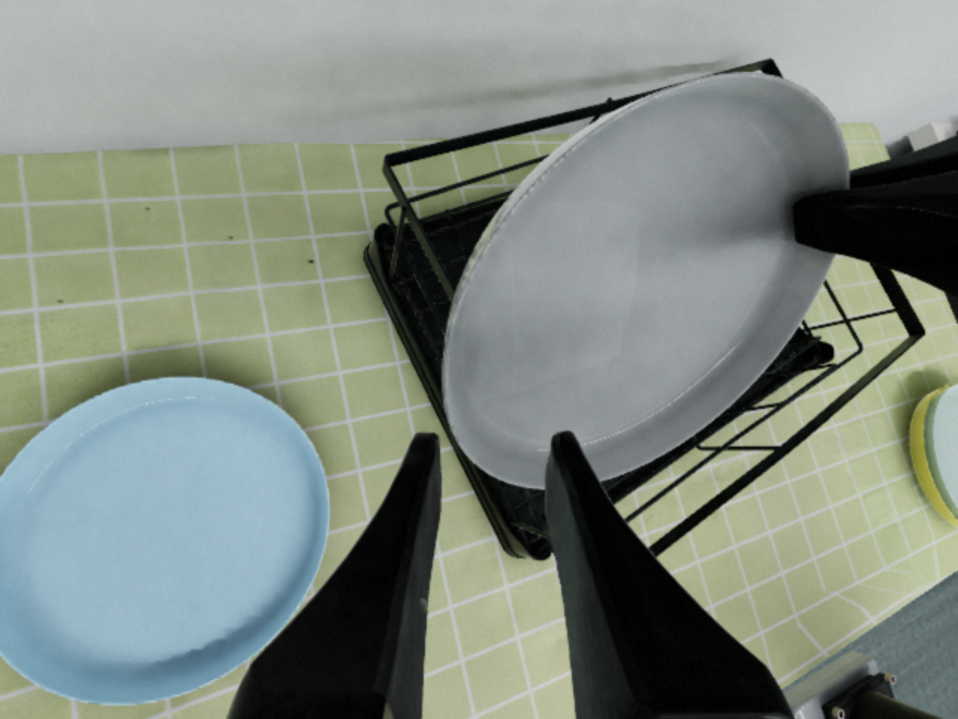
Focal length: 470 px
1. Tell me the distance from the camera to the blue plate at (154, 523).
(A) 14.5 cm
(B) 29.6 cm
(B)
2. Please estimate how far the gray plate at (675, 313) lies ahead of the gripper tips along its pointing axis.
(A) 9.7 cm
(B) 22.0 cm
(C) 14.6 cm
(A)
3. Is the separation between pixel (461, 92) and the tool tip below 58 cm?
(A) Yes
(B) No
(A)
